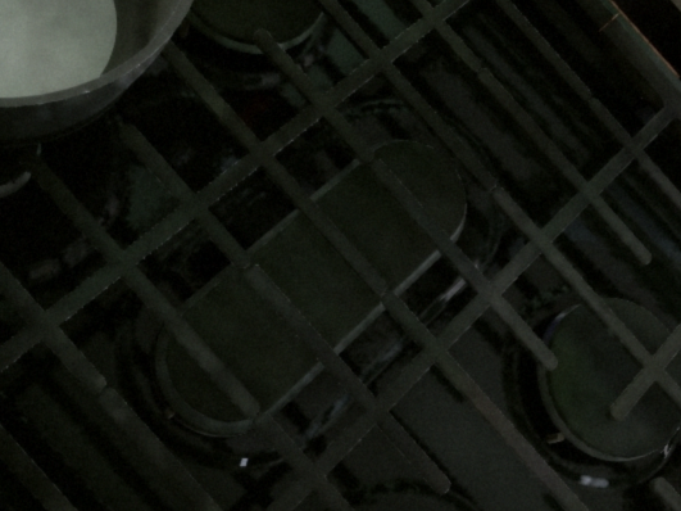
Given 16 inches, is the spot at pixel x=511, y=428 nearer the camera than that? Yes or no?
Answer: No.
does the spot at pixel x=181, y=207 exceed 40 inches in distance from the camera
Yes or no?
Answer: No.
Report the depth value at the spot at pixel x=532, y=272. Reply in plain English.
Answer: Maybe 25.6 inches.
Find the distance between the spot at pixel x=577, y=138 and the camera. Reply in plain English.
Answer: Estimated at 26.4 inches.
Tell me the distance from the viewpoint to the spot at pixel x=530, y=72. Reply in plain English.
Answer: It's about 26.5 inches away.
